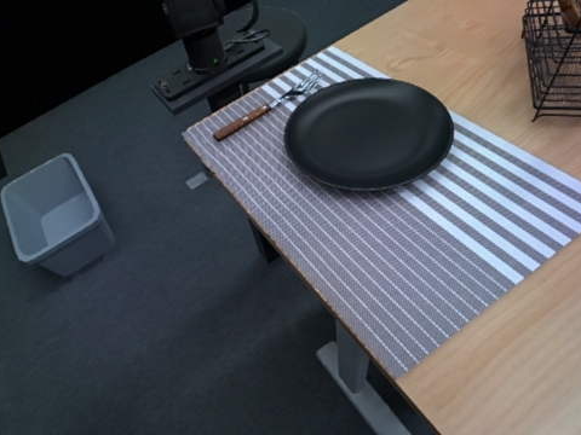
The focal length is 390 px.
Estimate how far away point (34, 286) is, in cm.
132.7
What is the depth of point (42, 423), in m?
1.053
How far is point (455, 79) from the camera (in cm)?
56.5
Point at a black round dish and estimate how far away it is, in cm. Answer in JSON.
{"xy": [404, 121], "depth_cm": 52.4}
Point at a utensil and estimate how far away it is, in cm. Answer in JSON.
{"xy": [570, 7], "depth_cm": 35.6}
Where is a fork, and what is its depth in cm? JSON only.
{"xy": [297, 91], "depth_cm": 61.3}
